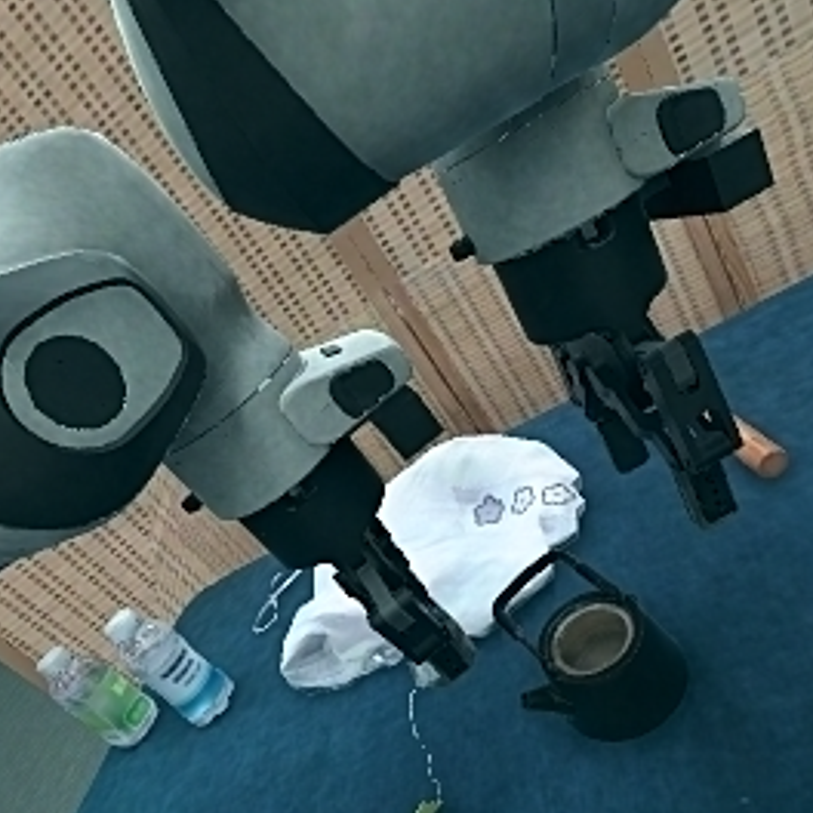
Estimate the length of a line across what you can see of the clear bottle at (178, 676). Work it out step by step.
Physical size ≈ 13.3 cm
Edges: (134, 634), (219, 714)
Apparent size = √((219 - 134)² + (714 - 634)²) = 117 px
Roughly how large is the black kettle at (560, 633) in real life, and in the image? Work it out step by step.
Physical size ≈ 14.0 cm
Edges: (509, 582), (655, 728)
Apparent size = √((655 - 509)² + (728 - 582)²) = 206 px
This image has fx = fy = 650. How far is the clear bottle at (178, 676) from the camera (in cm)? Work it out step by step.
Distance from the camera = focal length × physical size / apparent size = 650 × 13.3 / 117 = 73.9 cm
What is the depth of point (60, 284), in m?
0.221
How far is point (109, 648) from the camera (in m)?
1.292
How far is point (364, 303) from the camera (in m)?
1.115
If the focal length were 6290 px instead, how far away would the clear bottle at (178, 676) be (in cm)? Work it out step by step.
Distance from the camera = focal length × physical size / apparent size = 6290 × 13.3 / 117 = 715.0 cm
